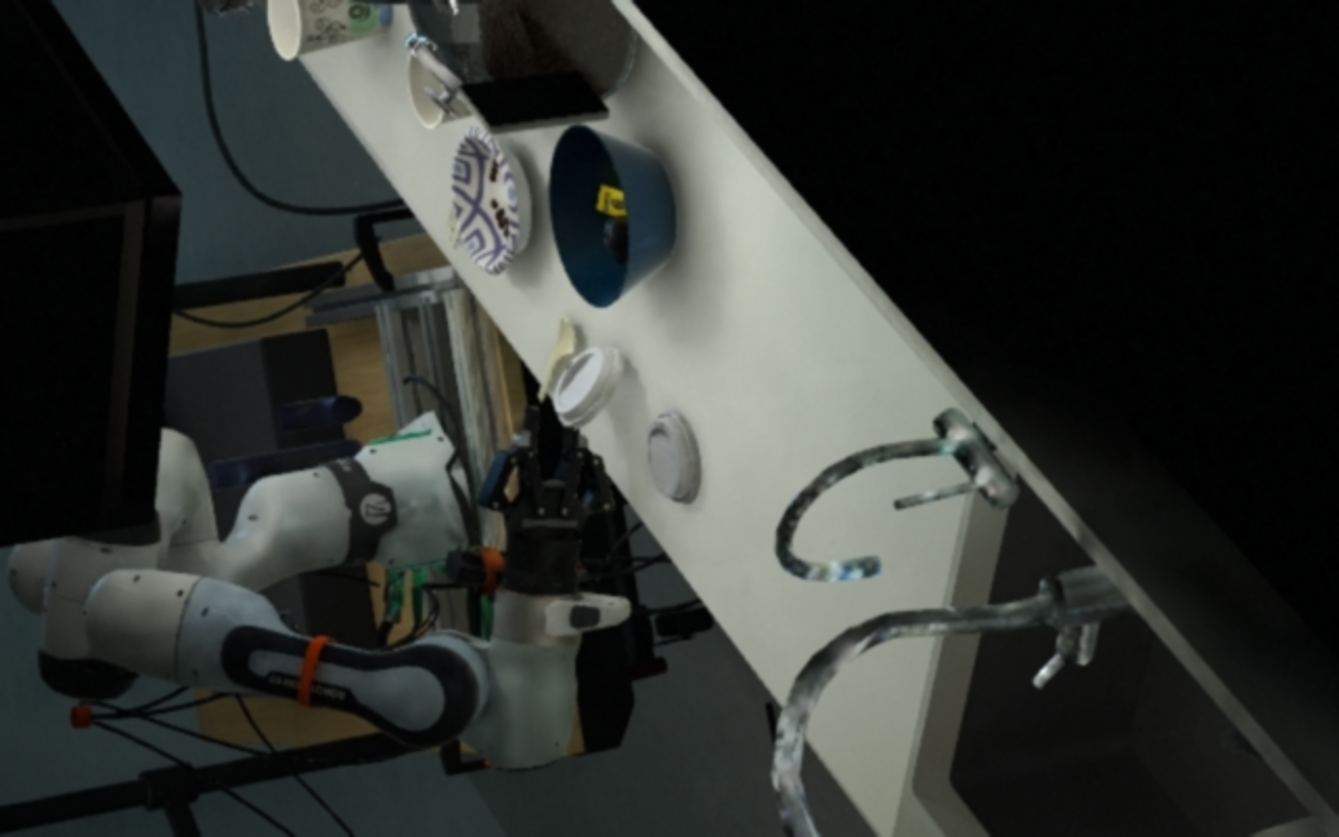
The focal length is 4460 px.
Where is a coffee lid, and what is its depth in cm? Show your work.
Location: (676, 446)
Edge pixels: (665, 410), (680, 501)
Span in pixels = sqrt((680 - 665)^2 + (501 - 410)^2) = 92 px
Physical span: about 8.9 cm
Depth = focal length * physical span / span in pixels = 4460 * 8.9 / 92 = 431.5 cm
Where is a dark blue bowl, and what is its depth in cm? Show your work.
Location: (574, 176)
Edge pixels: (603, 132), (623, 294)
Span in pixels = sqrt((623 - 603)^2 + (294 - 132)^2) = 163 px
Physical span: about 15.4 cm
Depth = focal length * physical span / span in pixels = 4460 * 15.4 / 163 = 421.4 cm
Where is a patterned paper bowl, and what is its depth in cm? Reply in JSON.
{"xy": [475, 233], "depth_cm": 459.2}
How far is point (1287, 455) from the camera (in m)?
3.560
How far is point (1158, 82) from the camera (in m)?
4.026
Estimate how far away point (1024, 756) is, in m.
4.023
